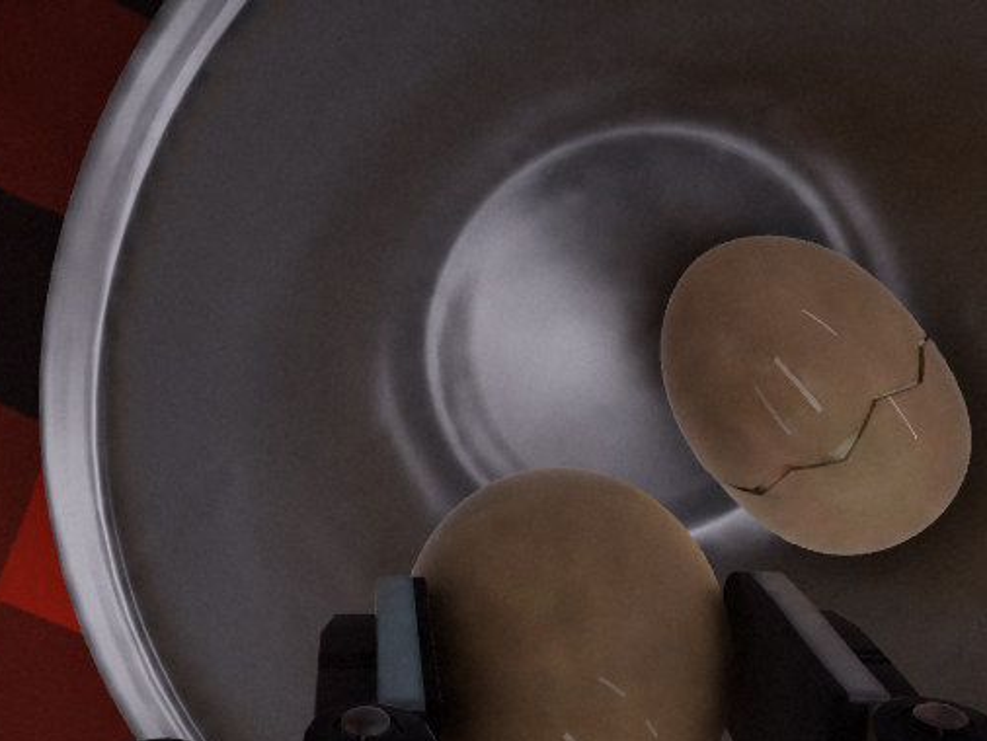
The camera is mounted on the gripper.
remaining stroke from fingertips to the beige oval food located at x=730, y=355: 0.051 m
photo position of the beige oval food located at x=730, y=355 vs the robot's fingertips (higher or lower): higher
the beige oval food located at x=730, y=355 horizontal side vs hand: right
